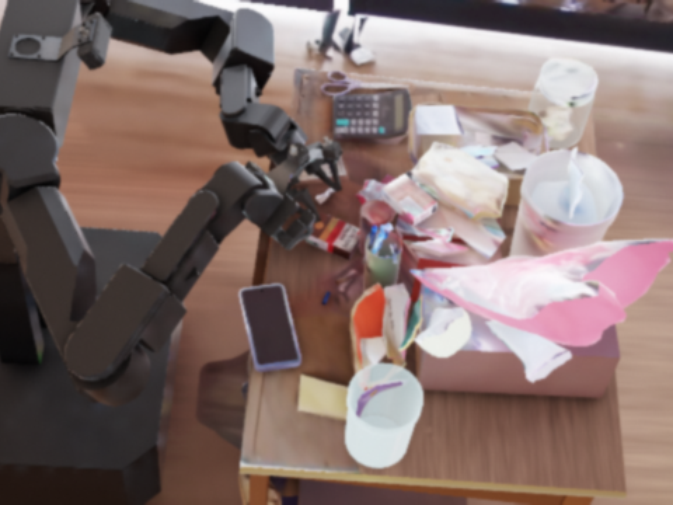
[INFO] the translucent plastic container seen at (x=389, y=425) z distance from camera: 1.99 m
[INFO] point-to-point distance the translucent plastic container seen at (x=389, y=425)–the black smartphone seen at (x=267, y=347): 0.24 m
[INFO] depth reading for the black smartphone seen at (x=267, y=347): 2.05 m
